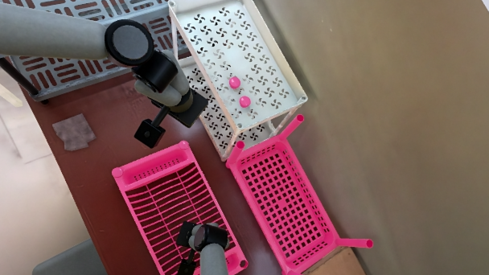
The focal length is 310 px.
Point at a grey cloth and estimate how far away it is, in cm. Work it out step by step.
Pixel: (76, 140)
Endpoints: (67, 118), (82, 147)
Apparent span = sqrt((82 - 67)^2 + (147 - 118)^2) = 33 px
Real span ≈ 10.0 cm
Distance = focal length * real span / apparent span = 310 * 10.0 / 33 = 93.9 cm
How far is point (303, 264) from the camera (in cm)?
98.8
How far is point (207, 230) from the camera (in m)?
0.699
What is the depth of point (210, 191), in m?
0.949
